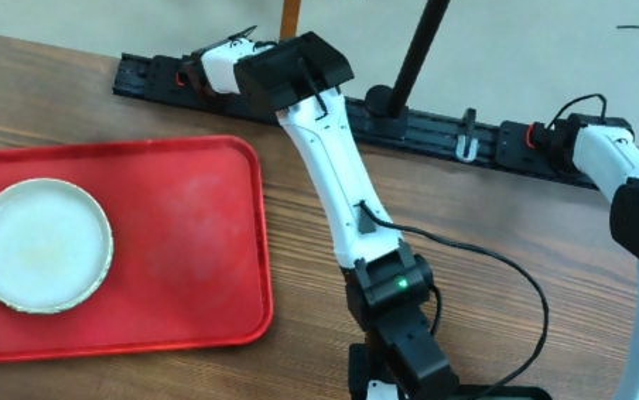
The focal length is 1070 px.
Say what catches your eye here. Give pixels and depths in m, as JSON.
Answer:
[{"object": "white plate", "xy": [28, 219], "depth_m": 1.419}]

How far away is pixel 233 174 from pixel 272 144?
72 millimetres

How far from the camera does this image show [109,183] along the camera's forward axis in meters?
1.471

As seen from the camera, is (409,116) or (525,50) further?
(525,50)

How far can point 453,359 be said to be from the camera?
1432 millimetres

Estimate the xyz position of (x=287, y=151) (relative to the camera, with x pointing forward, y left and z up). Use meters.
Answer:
(1.516, 0.045, 0.068)

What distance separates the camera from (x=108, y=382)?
1375mm

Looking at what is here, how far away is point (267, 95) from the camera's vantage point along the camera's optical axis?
1.062m

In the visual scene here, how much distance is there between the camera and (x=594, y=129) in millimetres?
1348

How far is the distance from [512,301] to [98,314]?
560mm

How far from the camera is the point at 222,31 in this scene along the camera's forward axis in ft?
7.916

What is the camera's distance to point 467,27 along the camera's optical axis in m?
2.475

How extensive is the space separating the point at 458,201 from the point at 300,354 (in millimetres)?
315

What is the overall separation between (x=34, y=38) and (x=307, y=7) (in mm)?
624

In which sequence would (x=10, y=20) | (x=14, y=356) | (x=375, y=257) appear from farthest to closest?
(x=10, y=20) → (x=14, y=356) → (x=375, y=257)

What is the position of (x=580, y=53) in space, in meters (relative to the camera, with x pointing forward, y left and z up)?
(2.478, -0.589, 0.333)

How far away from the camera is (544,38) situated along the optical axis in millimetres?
2483

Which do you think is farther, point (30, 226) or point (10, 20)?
point (10, 20)
